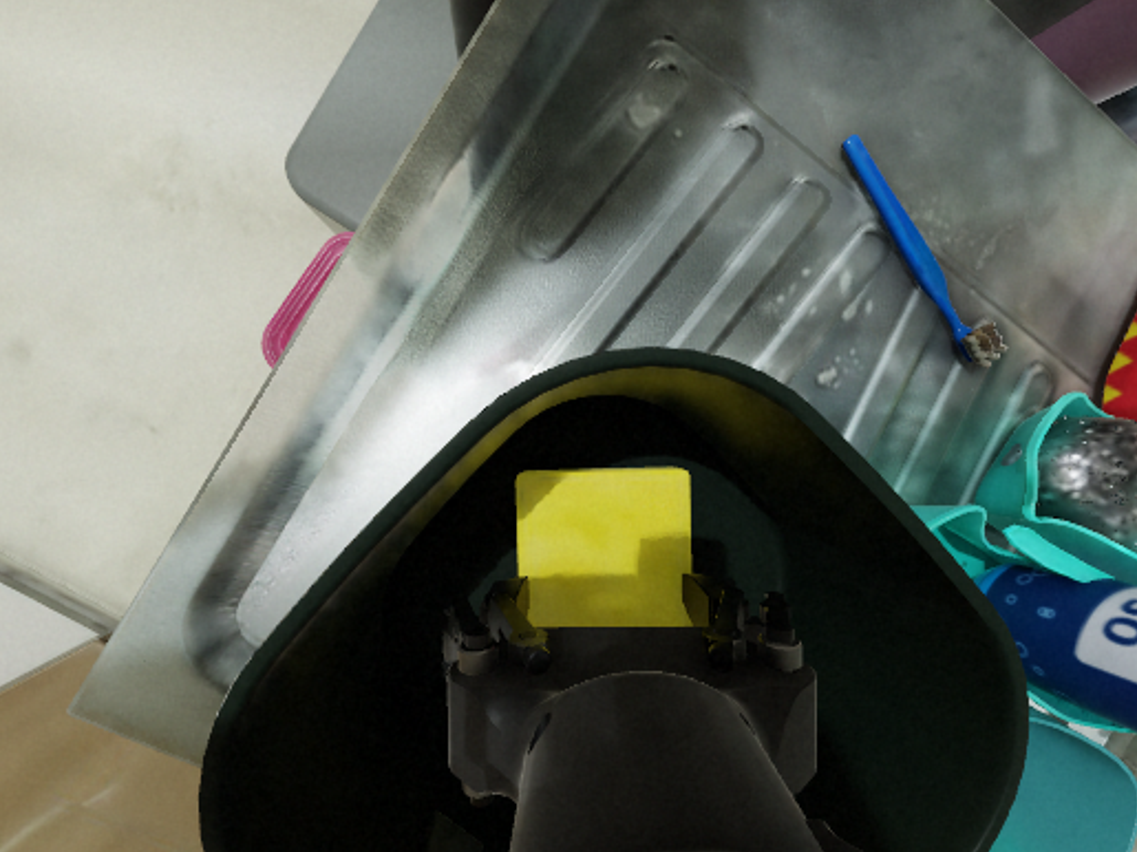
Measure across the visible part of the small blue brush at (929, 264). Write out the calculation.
Actual span ~ 15.1 cm
Edges: (845, 139), (992, 359)
Apparent span = sqrt((992 - 845)**2 + (359 - 139)**2) = 265 px
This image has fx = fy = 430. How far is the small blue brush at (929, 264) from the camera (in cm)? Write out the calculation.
Depth = focal length * actual span / apparent span = 430 * 15.1 / 265 = 24.5 cm
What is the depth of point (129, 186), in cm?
91.0
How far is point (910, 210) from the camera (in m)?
0.253
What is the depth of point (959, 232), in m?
0.258
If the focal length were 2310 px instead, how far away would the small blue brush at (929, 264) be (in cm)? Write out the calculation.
Depth = focal length * actual span / apparent span = 2310 * 15.1 / 265 = 131.6 cm
